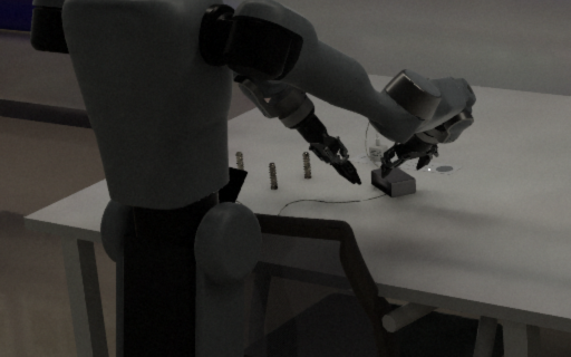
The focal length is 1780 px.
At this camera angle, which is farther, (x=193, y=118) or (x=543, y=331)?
(x=543, y=331)

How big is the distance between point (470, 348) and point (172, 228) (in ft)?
2.73

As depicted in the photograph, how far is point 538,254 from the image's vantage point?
3.34 meters

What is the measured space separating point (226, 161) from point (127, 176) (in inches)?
7.18

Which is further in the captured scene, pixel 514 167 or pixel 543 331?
pixel 543 331

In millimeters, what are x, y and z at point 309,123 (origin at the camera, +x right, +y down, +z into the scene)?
(49, -112, 3613)

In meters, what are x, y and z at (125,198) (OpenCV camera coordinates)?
(-0.274, 0.033, 3.049)

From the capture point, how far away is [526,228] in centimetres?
348.1

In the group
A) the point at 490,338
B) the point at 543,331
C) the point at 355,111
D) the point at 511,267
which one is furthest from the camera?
the point at 543,331

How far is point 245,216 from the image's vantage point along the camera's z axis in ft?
10.07

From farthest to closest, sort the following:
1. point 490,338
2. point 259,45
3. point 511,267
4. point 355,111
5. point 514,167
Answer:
point 514,167 > point 490,338 > point 511,267 > point 355,111 > point 259,45

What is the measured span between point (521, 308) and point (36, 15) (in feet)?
3.26

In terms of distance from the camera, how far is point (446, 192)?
371.9 centimetres

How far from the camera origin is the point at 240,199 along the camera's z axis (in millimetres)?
3801

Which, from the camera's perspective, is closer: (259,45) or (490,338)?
(259,45)

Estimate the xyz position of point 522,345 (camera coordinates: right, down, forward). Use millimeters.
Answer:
(427, 300, 3208)

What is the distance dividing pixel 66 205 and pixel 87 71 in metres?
0.93

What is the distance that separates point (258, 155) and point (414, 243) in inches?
28.12

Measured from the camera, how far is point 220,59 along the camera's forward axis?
2940mm

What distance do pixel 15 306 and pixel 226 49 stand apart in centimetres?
260.9

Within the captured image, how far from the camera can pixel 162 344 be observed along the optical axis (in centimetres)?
311.4

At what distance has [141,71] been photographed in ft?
9.54

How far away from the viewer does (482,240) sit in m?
3.44
